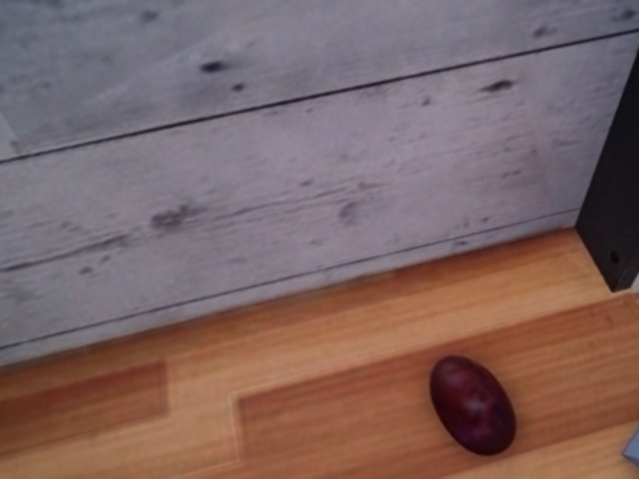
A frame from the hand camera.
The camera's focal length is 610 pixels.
The camera sees pixel x=320, y=323 at a depth of 30 cm.
Comparing how far pixel x=289, y=442 and pixel x=581, y=262 are from the camera, the nearer is pixel x=289, y=442.
Pixel x=47, y=445 lies at roughly 28 cm from the camera.
